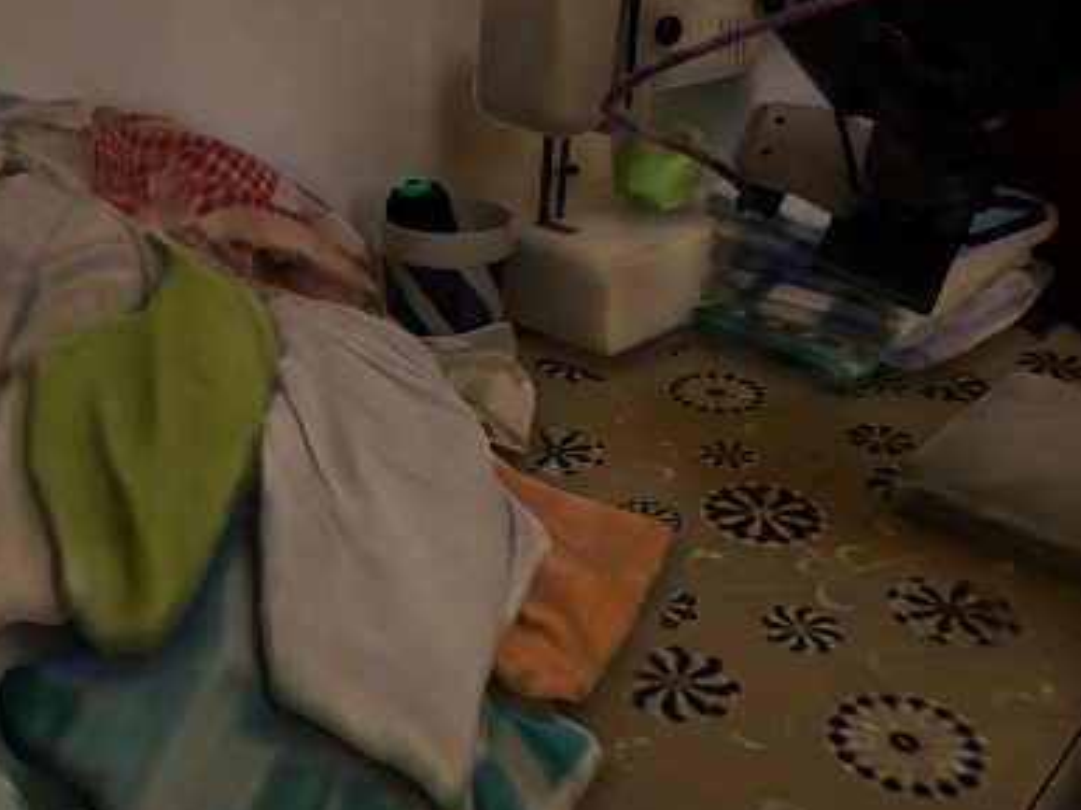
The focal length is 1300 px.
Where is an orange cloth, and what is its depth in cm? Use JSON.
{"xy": [572, 648], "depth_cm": 55.3}
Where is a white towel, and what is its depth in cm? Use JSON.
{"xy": [376, 584], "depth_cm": 48.8}
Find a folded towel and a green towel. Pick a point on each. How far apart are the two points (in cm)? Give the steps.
Folded towel: at (1071, 500), depth ≈ 71.5 cm
Green towel: at (133, 435), depth ≈ 43.1 cm
Offset in the image plane ≈ 43.4 cm
Depth offset = 71.5 - 43.1 = 28.4 cm
Straight-line distance = sqrt(offset in the image plane^2 + depth offset^2) = sqrt(43.4^2 + 28.4^2) = 51.9 cm
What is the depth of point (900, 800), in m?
0.52
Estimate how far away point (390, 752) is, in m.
0.43
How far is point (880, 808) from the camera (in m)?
0.52
